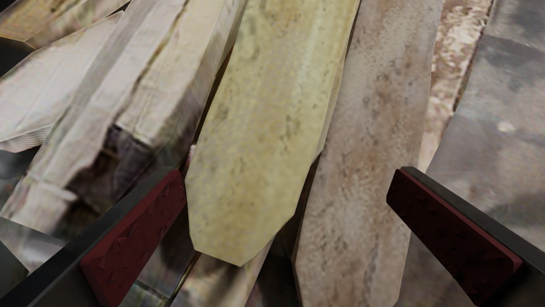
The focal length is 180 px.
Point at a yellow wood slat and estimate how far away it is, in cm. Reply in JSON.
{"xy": [231, 158], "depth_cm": 12.5}
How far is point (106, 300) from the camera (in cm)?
4.2
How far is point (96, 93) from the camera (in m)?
0.161
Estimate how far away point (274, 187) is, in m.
0.120
